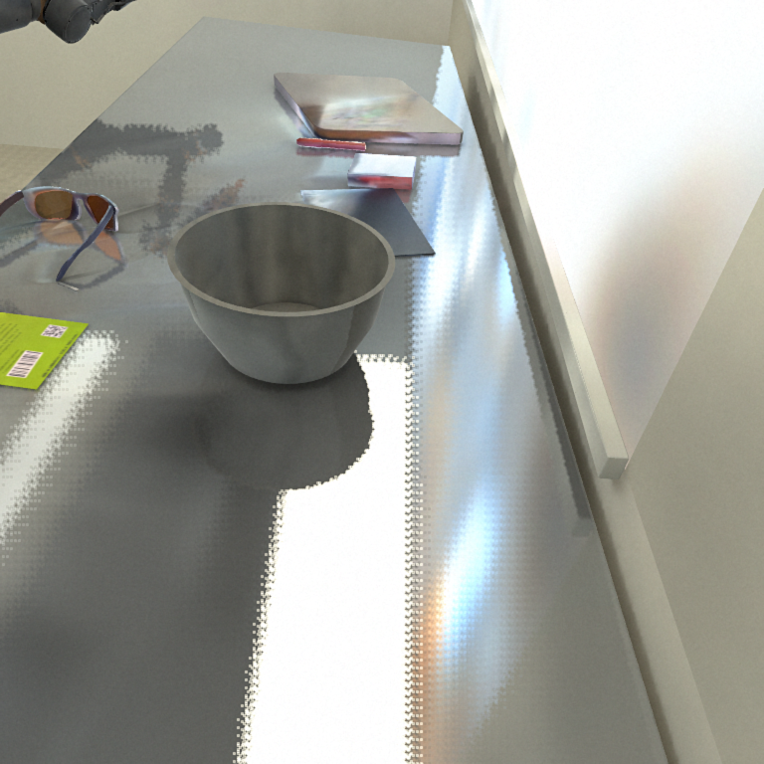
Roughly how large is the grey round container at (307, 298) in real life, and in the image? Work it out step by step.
Actual size ~ 21.8 cm
Edge pixels: (168, 247), (373, 323)
Size in pixels = sqrt((373 - 168)**2 + (323 - 247)**2) = 219 px
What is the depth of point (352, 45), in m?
1.783
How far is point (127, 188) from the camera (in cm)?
97.4
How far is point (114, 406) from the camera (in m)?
0.619
